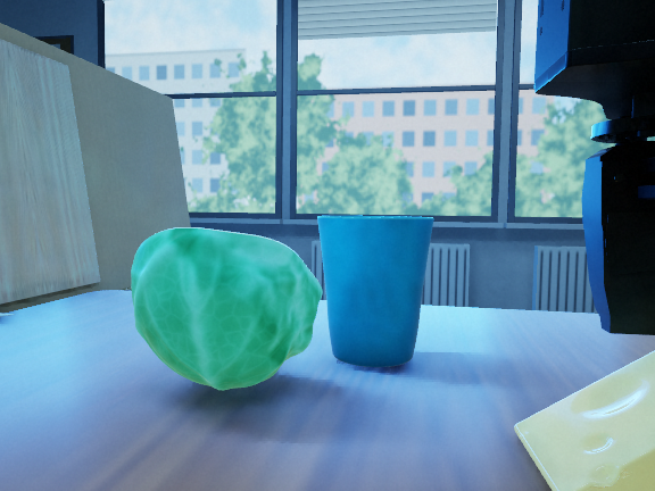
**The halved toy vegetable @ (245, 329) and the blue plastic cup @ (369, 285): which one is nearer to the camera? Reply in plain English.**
The halved toy vegetable is closer to the camera.

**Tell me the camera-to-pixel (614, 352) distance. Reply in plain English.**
Approximately 22.3 cm.

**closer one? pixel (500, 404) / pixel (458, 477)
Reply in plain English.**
I'd say pixel (458, 477).

